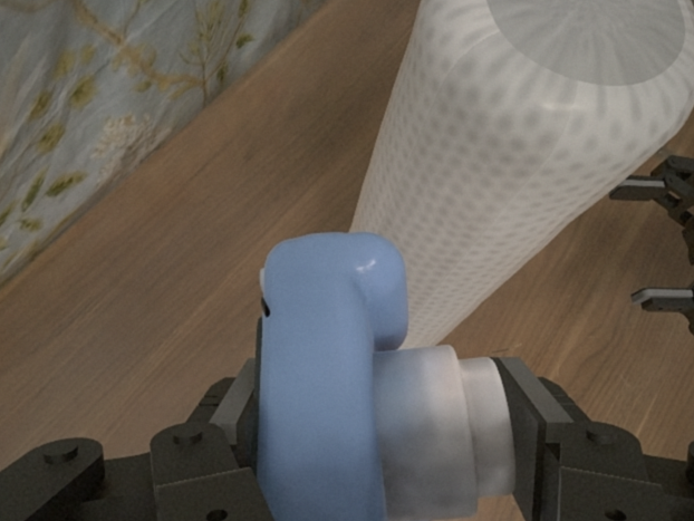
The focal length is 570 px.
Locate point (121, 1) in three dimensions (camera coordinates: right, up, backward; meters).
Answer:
(-0.194, 0.222, -0.493)

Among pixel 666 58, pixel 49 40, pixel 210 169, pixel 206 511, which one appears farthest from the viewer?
pixel 210 169

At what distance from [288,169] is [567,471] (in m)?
0.639

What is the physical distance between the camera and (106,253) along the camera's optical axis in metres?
0.622

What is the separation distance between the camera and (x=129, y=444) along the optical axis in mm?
552

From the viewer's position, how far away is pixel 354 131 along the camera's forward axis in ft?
2.380

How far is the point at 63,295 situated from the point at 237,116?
29.0 centimetres

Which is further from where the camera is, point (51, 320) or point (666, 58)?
point (51, 320)

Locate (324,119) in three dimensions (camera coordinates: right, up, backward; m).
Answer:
(-0.029, 0.178, -0.726)

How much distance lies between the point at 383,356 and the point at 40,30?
415 millimetres

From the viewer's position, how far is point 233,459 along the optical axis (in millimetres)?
89

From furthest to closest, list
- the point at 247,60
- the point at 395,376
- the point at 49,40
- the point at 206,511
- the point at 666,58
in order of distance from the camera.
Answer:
the point at 247,60 → the point at 49,40 → the point at 666,58 → the point at 395,376 → the point at 206,511

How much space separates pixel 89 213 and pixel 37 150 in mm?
151

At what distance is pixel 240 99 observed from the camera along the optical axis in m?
0.721

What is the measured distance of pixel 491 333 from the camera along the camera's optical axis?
644 millimetres

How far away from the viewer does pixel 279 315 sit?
11.9 centimetres

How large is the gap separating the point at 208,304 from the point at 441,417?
53.5cm

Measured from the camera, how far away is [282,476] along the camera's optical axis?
0.329ft

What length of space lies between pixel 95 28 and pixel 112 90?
2.71 inches

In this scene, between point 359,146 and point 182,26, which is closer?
point 182,26

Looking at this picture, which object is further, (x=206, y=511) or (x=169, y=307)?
(x=169, y=307)

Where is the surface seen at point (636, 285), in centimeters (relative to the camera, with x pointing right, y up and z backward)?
(35.0, -3.0, -69.2)

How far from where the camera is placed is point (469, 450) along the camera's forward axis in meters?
0.106
